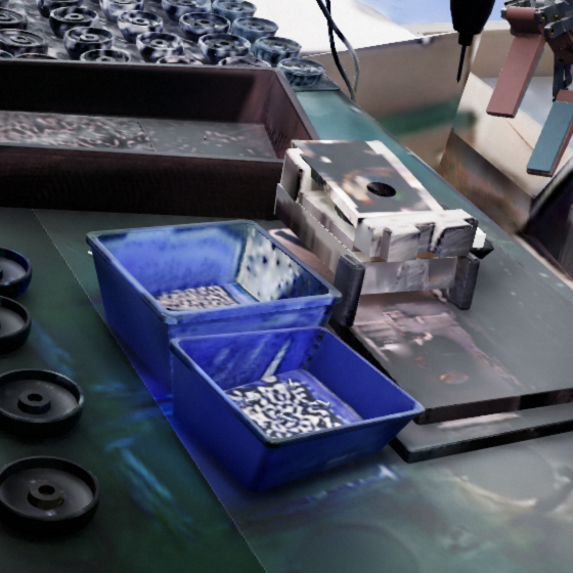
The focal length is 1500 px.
Question: I need to know if the black round disc seen at 49,397 is closer than 200 cm to the camera.
Answer: Yes

Question: Measured from the camera, is the surface at 151,24 farther than the blue bin seen at 371,398?
Answer: Yes

Question: How far from the black round disc seen at 49,397 is the surface at 182,76 in centimeters? Roughly is fine.
Answer: 56

Question: Using depth, how far is the surface at 52,568 from the blue bin seen at 371,398 in centimeters? Roughly is fine.
Answer: 27

